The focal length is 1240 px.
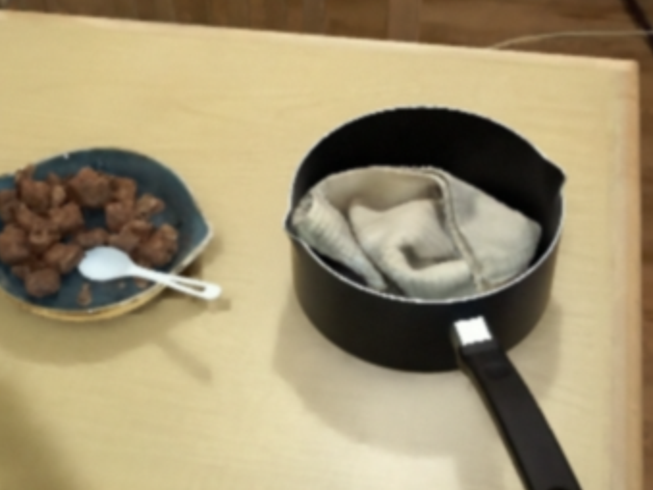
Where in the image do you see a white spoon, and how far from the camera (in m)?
(95, 267), 0.990 m

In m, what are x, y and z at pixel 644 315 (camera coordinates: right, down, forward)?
(0.489, 0.108, 1.951)

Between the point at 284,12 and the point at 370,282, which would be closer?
the point at 370,282

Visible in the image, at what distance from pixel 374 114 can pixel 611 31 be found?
5.071ft

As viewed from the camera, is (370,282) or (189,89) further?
(189,89)

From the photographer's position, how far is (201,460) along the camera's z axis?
0.881 meters

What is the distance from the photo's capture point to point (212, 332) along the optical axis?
957 millimetres

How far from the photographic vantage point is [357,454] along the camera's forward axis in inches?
34.76

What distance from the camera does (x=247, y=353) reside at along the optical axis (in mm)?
943

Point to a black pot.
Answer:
(511, 309)

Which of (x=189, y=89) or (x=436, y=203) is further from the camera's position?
(x=189, y=89)

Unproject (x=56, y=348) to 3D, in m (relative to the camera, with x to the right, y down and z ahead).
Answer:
(-0.208, 0.080, 0.949)

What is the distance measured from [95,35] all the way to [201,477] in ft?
1.700

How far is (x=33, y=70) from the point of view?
117.3 cm

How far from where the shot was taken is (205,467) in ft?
2.875

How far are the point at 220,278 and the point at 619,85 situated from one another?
41.7cm

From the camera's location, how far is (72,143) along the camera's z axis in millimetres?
1103

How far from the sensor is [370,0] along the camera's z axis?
2.498 m

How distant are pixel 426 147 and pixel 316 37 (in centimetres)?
23.1
